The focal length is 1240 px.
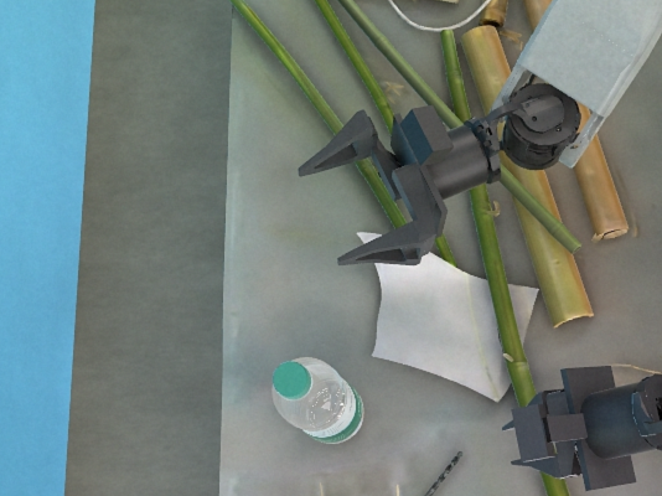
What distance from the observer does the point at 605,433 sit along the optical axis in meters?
1.008

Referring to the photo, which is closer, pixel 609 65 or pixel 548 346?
pixel 609 65

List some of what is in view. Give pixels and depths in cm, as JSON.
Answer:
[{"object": "tan bamboo tube", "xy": [593, 171], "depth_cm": 123.4}, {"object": "thin green bamboo stick", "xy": [394, 55], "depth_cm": 128.6}, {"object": "clear water bottle", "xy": [321, 417], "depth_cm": 107.2}]

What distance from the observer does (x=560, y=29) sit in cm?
107.6

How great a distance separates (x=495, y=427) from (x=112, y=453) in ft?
3.511

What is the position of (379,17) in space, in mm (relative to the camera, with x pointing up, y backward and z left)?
(248, -1337, -53)

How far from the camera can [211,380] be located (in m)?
2.114

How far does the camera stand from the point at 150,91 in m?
2.279

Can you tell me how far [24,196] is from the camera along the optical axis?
2.001m

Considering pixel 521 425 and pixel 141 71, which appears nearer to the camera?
pixel 521 425

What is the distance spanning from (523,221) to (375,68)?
9.31 inches

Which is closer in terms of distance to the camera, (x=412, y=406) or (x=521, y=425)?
(x=521, y=425)

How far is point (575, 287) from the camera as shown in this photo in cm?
120.5

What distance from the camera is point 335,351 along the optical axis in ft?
4.101

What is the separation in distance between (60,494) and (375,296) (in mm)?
1040

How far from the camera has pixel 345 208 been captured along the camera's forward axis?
50.70 inches

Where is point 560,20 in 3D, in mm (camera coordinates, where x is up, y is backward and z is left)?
(198, -1075, -200)

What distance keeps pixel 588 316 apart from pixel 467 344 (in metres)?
0.121
